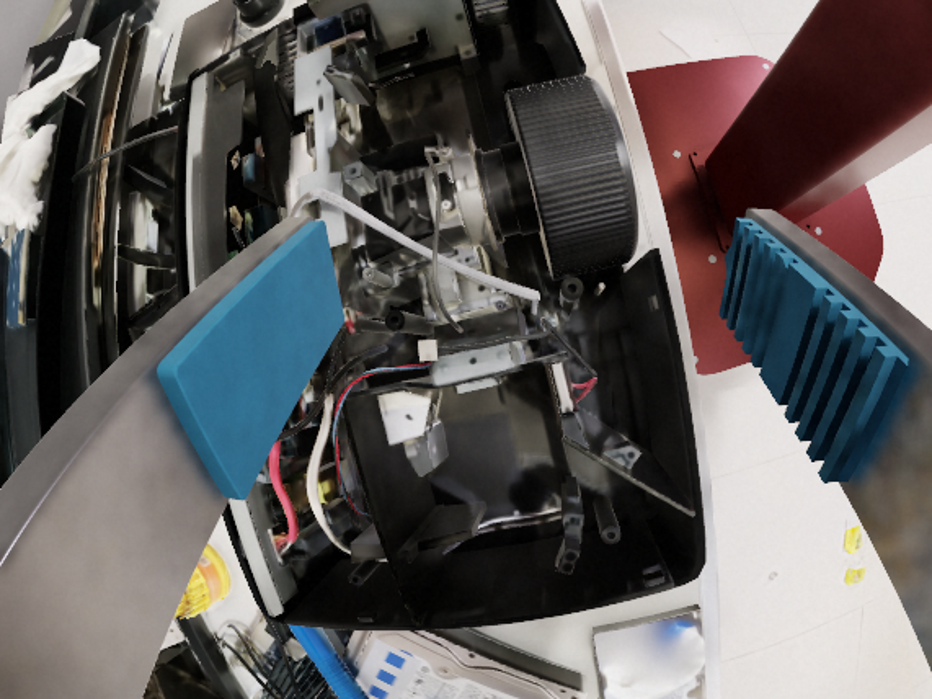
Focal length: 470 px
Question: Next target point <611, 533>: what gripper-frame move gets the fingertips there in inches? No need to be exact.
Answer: right: 2; down: 6; forward: 2

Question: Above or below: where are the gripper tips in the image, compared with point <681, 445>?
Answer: above

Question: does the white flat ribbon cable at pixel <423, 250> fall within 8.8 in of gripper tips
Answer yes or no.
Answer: yes

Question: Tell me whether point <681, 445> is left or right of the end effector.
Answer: right

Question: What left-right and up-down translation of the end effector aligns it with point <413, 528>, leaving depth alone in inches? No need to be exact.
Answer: left: 2; down: 7

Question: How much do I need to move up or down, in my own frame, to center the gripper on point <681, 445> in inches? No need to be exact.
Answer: down: 4

